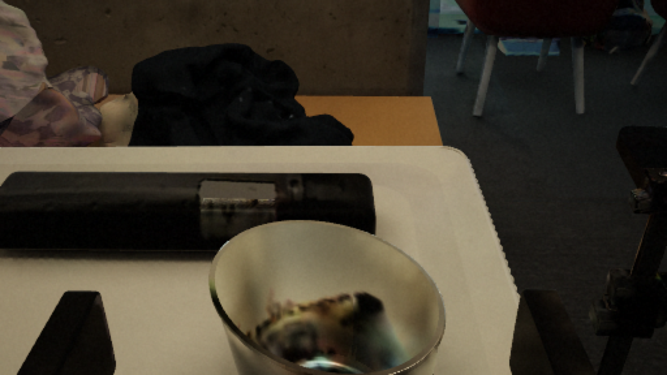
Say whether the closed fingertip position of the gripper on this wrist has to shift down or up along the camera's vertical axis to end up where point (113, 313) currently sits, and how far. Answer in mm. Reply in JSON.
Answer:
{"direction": "down", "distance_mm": 35}

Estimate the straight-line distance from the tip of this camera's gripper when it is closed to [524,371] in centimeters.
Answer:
4.9

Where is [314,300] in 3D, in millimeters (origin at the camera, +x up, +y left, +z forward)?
(-47, 8, 275)

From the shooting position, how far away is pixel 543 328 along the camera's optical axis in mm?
124

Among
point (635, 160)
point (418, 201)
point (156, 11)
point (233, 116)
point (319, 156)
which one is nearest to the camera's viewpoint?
point (418, 201)

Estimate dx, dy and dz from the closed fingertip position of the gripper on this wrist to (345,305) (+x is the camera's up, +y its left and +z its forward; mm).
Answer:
(-25, -10, 119)

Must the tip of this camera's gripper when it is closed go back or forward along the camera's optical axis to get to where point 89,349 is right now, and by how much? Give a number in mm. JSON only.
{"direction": "back", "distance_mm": 23}

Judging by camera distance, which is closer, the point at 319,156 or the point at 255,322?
the point at 255,322

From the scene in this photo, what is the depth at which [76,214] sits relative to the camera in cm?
33.0

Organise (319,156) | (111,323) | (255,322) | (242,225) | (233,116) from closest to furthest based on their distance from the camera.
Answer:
(255,322)
(111,323)
(242,225)
(319,156)
(233,116)

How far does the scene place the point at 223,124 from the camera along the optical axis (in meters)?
0.644

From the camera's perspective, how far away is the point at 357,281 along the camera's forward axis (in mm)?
265

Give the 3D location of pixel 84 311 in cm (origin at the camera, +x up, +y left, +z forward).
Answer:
(-2.4, 4.8, 12.8)

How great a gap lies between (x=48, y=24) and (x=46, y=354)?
83.0 centimetres

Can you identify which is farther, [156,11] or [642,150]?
[156,11]

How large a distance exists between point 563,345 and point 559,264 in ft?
5.686

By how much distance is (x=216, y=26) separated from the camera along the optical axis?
0.846 m

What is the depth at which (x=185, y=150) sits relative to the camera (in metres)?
0.425

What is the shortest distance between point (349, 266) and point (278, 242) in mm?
30

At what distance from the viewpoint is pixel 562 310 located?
12.8 cm

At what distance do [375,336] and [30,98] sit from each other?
452 millimetres

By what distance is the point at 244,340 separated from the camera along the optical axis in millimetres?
205

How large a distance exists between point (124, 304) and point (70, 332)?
19.9cm

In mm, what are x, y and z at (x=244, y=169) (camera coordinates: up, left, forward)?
(11, 55, 408)

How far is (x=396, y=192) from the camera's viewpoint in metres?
0.390

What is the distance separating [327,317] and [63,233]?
0.149 metres

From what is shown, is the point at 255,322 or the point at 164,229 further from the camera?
the point at 164,229
